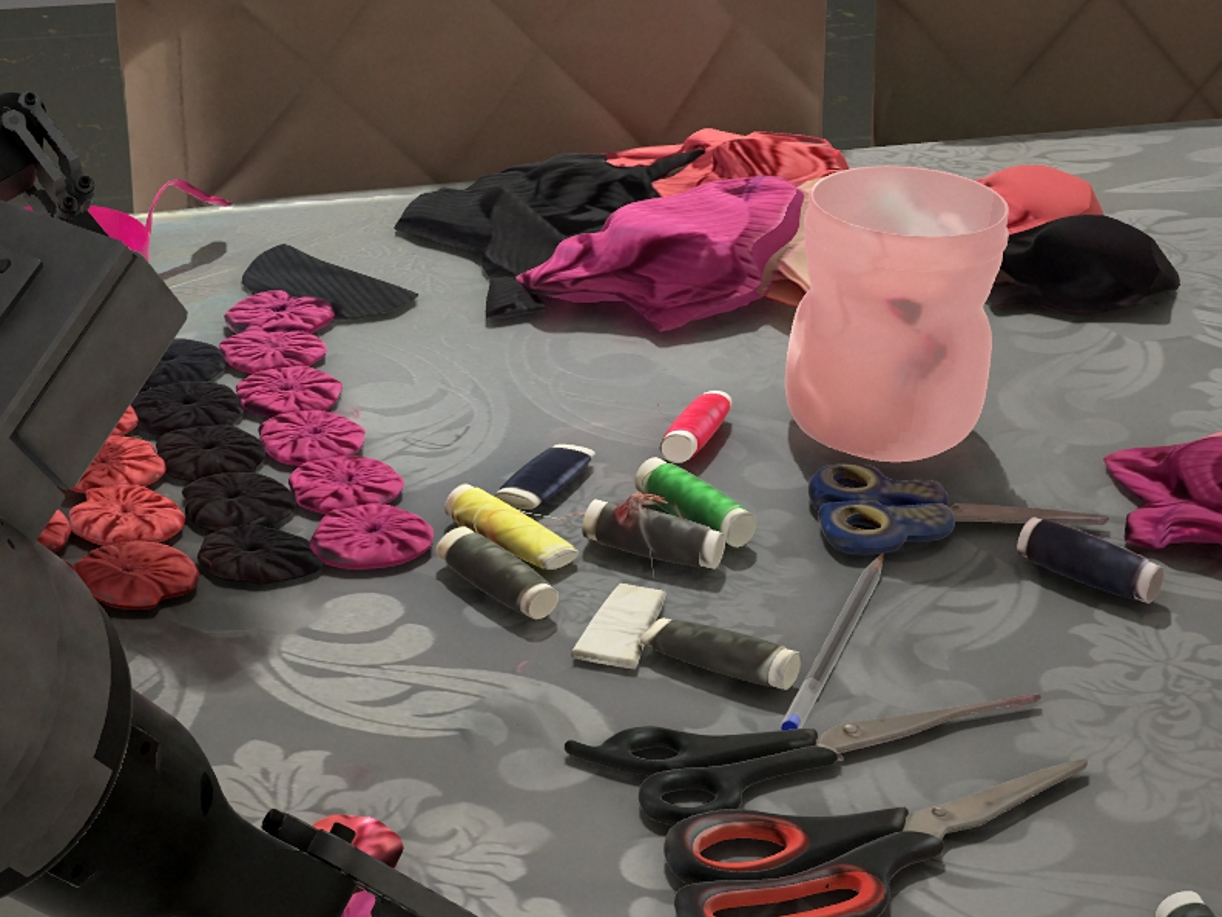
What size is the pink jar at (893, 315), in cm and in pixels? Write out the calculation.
Real size ≈ 14.0 cm
Endpoints: (873, 459), (914, 166)
Size in the image = √((914 − 873)² + (459 − 166)²) = 296 px
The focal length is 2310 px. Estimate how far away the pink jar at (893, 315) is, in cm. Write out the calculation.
Distance = focal length × real size ÷ size in the image = 2310 × 14.0 ÷ 296 = 109.3 cm
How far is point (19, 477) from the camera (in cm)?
41.0
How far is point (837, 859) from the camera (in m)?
0.773
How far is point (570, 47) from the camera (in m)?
1.400
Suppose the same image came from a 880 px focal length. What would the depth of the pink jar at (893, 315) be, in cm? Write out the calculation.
Distance = focal length × real size ÷ size in the image = 880 × 14.0 ÷ 296 = 41.6 cm
